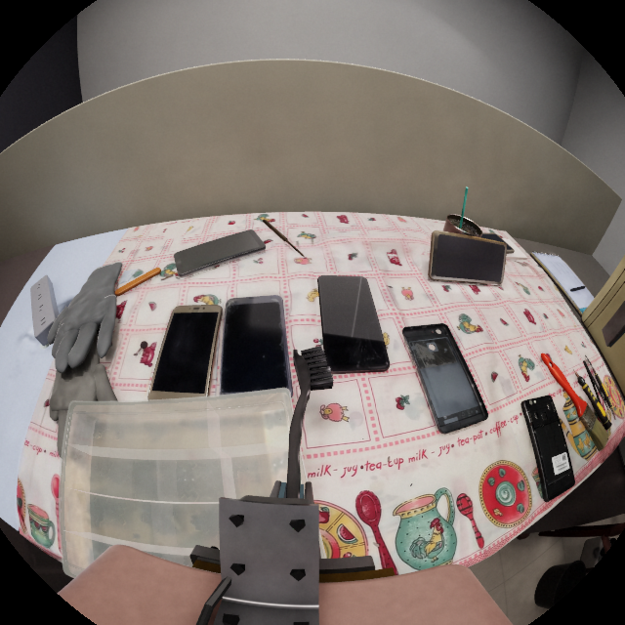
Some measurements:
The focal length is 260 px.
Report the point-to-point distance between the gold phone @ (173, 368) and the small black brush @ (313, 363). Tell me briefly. They're about 175 millimeters apart.
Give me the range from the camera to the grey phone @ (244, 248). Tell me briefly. About 428 millimeters.
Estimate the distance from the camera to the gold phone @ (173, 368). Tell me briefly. Somewhere near 269 millimeters.
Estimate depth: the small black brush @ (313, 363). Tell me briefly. The small black brush @ (313, 363) sits about 207 millimeters away.
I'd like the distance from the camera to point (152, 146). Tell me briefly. I'd estimate 383 millimeters.
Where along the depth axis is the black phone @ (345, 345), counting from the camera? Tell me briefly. Maybe 309 millimeters.
